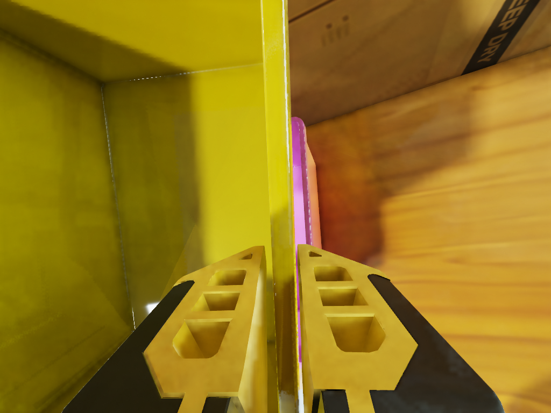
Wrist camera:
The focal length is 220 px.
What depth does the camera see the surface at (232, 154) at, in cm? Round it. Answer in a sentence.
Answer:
From where the picture was taken, the surface at (232, 154) is about 21 centimeters away.
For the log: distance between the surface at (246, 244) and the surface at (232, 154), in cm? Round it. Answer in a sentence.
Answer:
Between the surface at (246, 244) and the surface at (232, 154), the distance is 9 centimeters.
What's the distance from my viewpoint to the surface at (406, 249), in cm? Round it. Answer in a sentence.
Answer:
Measured from the camera, the surface at (406, 249) is 34 centimeters away.
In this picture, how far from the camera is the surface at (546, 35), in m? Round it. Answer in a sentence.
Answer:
The surface at (546, 35) lies at roughly 0.28 meters from the camera.
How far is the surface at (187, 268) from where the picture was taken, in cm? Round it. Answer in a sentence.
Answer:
In camera coordinates, the surface at (187, 268) has a depth of 23 centimeters.
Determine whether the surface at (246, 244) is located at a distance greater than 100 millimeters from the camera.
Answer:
Yes.
